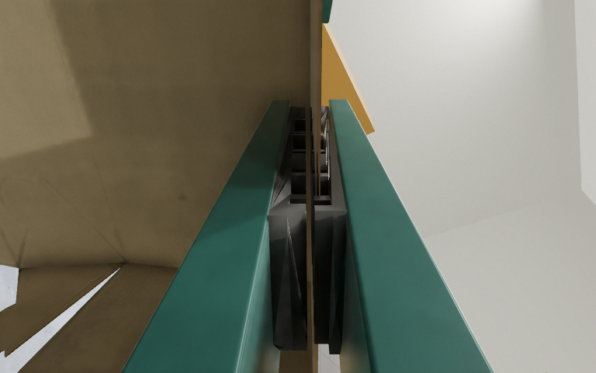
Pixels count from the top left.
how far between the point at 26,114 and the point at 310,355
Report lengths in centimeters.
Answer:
11
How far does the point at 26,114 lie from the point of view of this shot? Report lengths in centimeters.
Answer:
11
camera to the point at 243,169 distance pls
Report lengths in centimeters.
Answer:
5
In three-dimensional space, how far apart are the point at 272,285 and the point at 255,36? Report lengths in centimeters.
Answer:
7
